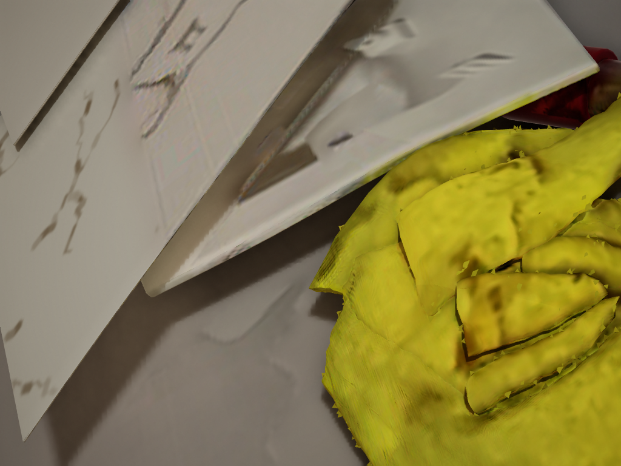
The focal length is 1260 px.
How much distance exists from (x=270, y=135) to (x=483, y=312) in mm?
99

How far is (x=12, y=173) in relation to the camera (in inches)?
13.99

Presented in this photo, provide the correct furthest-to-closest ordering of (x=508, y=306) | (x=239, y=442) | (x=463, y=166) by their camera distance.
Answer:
(x=239, y=442)
(x=463, y=166)
(x=508, y=306)

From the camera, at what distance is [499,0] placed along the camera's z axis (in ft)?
1.021

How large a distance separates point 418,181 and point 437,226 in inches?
0.77

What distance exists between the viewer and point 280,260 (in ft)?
1.119

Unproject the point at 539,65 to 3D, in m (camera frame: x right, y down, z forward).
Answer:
(0.052, -0.038, 0.285)

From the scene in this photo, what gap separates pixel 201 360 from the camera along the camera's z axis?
340mm

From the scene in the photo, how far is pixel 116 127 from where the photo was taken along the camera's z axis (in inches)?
13.05

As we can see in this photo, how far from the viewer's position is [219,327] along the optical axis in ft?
1.122

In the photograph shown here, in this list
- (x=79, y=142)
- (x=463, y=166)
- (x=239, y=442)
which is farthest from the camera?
(x=79, y=142)

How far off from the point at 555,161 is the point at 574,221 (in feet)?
0.044

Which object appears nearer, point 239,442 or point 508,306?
point 508,306

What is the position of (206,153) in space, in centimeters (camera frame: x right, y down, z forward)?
(-2.5, -1.9, 30.0)

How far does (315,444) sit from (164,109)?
0.303 feet

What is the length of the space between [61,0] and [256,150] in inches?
3.68

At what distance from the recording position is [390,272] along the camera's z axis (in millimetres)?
274

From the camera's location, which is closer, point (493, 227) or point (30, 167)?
point (493, 227)

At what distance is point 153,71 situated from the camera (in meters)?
0.334

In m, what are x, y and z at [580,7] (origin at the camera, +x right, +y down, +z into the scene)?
(0.069, -0.058, 0.323)

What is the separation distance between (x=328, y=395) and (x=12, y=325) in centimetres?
8.1

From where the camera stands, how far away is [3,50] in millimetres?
392

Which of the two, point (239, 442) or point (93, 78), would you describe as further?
point (93, 78)
